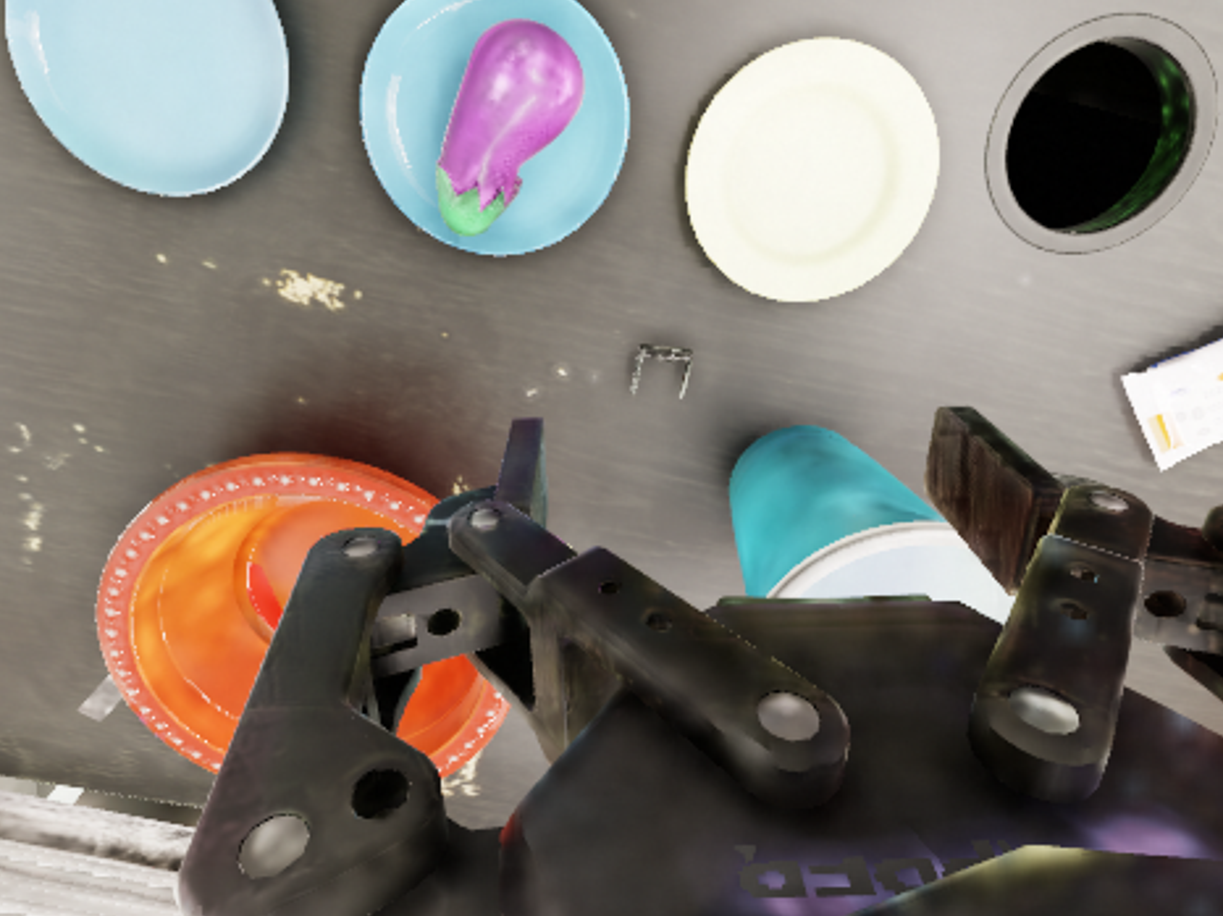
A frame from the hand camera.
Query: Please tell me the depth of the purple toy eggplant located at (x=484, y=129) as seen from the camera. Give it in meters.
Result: The depth is 0.245 m.
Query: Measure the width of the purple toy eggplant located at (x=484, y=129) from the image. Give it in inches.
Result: Looks like 1.4 in.
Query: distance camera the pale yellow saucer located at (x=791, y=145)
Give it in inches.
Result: Estimated at 11.1 in.
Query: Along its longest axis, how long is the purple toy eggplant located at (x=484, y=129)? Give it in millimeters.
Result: I'd guess 76 mm.
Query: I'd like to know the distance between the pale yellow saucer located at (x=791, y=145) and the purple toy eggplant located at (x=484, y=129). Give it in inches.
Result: That's roughly 4.7 in.
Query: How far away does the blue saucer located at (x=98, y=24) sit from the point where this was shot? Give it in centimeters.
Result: 26.4 cm.
